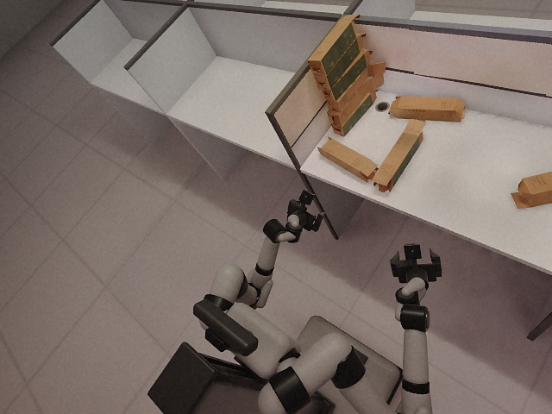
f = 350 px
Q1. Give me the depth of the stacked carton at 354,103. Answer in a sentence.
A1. The stacked carton at 354,103 is at a depth of 1.46m.

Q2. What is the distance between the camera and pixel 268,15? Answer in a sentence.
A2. The z-distance from the camera to pixel 268,15 is 1.61m.

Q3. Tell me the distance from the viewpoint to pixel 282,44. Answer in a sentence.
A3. The picture puts pixel 282,44 at a depth of 1.72m.

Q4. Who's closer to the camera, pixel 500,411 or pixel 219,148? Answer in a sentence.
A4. Of the two, pixel 500,411 and pixel 219,148, the one nearest the camera is pixel 500,411.

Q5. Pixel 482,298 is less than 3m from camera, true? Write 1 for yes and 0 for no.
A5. 1

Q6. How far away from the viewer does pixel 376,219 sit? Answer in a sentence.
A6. The picture puts pixel 376,219 at a depth of 2.09m.

